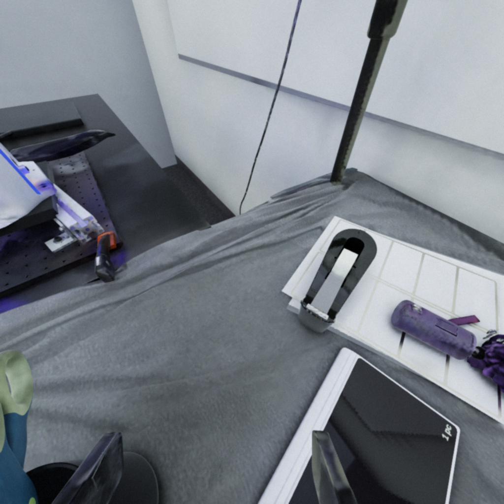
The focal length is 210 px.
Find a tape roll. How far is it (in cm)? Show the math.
Position in the image: (344, 264)
Opposite edges: (338, 275), (350, 251)
Size in the image = sqrt((350 - 338)^2 + (275 - 251)^2) = 27 px
Physical size: about 3.7 cm
Depth = focal length * physical size / size in the image = 210 * 3.7 / 27 = 28.8 cm
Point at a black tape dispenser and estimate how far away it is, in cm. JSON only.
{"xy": [324, 293], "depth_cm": 24.7}
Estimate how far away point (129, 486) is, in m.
0.147
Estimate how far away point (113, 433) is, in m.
0.091
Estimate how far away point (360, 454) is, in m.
0.192
